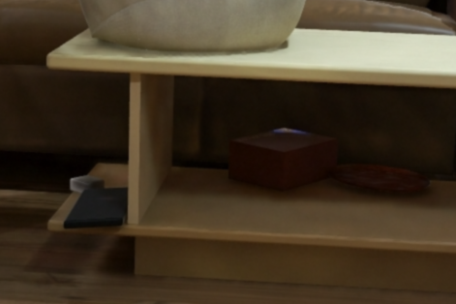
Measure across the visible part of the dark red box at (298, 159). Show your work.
Real size ≈ 23.8 cm
Endpoints: (229, 156), (336, 162)
Size in the image = √((336 - 229)² + (162 - 156)²) = 107 px
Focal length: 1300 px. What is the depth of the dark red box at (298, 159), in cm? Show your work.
Depth = focal length × real size / size in the image = 1300 × 23.8 / 107 = 289.2 cm
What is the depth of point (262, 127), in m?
3.018
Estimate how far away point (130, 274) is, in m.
2.528
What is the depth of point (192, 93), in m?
3.014
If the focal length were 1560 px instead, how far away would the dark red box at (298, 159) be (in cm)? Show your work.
Depth = focal length × real size / size in the image = 1560 × 23.8 / 107 = 347.0 cm
